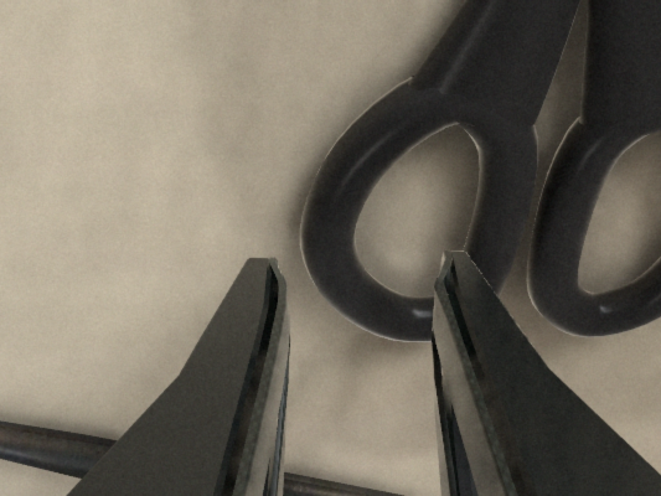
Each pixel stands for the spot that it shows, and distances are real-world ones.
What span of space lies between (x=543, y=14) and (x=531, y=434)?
0.06 meters

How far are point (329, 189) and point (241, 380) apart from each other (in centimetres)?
4.2

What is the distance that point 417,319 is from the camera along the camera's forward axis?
15.8 centimetres

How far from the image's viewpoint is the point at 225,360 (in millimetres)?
104

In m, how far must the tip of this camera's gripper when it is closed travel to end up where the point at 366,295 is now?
0.02

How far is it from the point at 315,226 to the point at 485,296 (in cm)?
3.3

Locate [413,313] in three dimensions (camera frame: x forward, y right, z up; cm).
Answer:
(15.8, 1.5, -1.2)

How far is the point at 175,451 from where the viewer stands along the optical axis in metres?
0.09

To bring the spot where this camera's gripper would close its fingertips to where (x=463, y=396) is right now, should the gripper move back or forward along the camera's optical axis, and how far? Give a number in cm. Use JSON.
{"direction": "back", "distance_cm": 3.5}

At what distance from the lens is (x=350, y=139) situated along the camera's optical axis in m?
0.13

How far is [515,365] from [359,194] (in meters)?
0.04

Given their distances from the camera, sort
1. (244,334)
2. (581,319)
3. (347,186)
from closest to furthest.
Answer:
(244,334) → (347,186) → (581,319)

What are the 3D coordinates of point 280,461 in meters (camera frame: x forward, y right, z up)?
(0.125, -0.007, -0.030)

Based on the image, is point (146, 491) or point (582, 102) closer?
point (146, 491)

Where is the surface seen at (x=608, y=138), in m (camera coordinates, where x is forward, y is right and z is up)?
(0.130, 0.041, 0.016)

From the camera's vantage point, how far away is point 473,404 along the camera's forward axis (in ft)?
0.31

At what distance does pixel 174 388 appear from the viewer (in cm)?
9.8

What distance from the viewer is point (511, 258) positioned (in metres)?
0.15

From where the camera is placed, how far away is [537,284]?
15.4cm

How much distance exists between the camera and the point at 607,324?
162mm

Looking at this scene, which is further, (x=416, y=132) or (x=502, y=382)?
(x=416, y=132)

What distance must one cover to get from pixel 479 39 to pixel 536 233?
0.137ft

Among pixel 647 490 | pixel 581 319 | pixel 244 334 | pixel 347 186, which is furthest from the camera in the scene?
pixel 581 319

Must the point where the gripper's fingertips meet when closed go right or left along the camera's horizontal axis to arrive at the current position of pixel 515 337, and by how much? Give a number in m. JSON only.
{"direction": "right", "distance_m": 0.017}

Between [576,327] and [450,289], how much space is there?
0.04 m

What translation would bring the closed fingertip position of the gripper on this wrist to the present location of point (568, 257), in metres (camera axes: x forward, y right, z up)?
(0.012, 0.035, 0.006)
